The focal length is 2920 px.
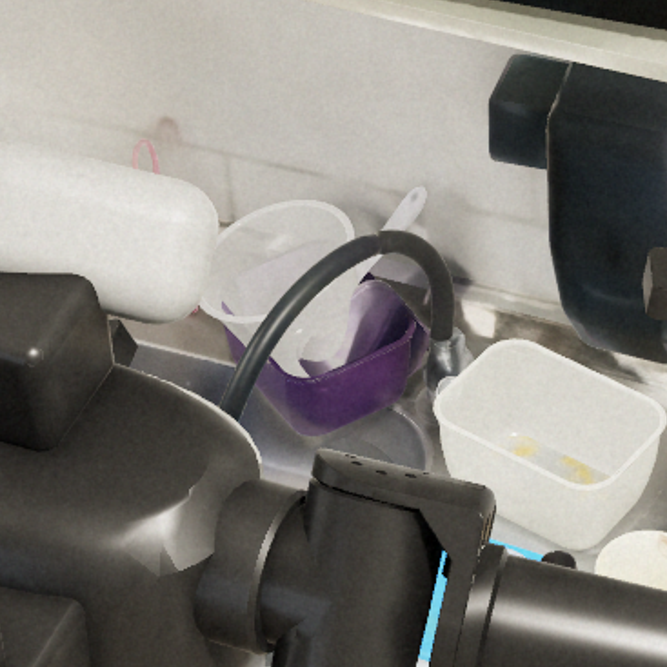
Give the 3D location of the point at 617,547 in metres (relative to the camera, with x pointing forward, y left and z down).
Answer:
(2.297, -0.224, 0.169)

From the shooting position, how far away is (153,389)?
1794 mm

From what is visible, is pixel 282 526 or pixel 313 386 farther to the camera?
pixel 313 386

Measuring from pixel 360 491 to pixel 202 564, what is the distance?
105 millimetres

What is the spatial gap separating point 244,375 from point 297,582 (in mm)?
599

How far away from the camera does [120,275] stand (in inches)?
68.78

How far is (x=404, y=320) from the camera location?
99.62 inches

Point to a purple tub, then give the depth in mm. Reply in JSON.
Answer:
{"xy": [322, 402], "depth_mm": 2499}

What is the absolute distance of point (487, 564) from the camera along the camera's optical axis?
170.7 centimetres

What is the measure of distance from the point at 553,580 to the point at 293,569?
153 mm

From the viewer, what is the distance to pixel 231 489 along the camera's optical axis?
5.723 feet

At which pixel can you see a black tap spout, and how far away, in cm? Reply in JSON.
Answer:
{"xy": [377, 246], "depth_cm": 235.6}

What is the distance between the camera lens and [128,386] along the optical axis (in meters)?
1.796

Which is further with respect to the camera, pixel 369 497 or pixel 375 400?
pixel 375 400

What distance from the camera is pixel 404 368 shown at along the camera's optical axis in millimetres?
2533

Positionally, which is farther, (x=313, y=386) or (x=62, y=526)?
(x=313, y=386)

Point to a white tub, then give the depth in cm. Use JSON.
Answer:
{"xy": [560, 440], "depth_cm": 250.4}

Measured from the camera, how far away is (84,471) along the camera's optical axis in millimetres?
1740

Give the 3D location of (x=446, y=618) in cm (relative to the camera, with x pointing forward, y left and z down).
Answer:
(169.2, -6.5, 16.6)

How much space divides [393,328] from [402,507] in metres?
0.837
